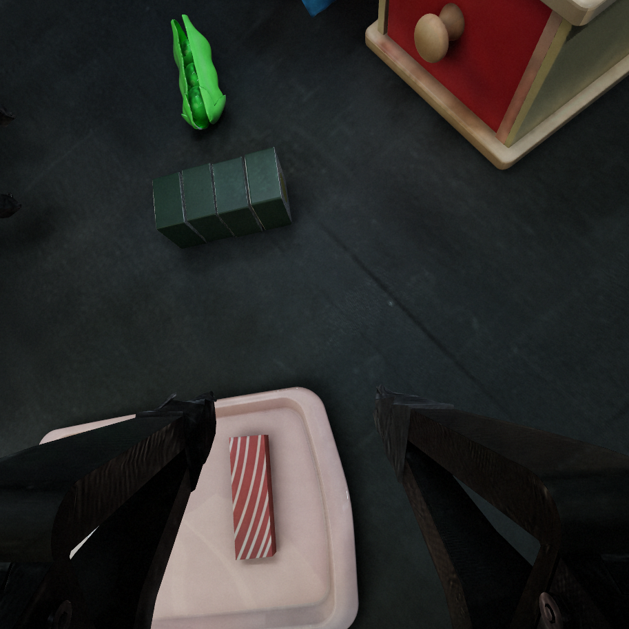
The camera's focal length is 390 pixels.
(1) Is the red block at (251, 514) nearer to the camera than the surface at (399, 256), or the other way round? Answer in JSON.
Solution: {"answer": "red block at (251, 514)"}
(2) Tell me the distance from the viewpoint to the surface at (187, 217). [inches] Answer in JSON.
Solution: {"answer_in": 10.5}
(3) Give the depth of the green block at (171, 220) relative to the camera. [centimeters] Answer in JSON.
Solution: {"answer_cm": 26.7}
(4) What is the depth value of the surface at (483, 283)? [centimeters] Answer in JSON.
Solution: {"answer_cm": 26.7}
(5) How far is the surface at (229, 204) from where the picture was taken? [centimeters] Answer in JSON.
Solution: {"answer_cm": 26.4}
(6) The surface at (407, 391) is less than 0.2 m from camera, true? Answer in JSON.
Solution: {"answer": false}
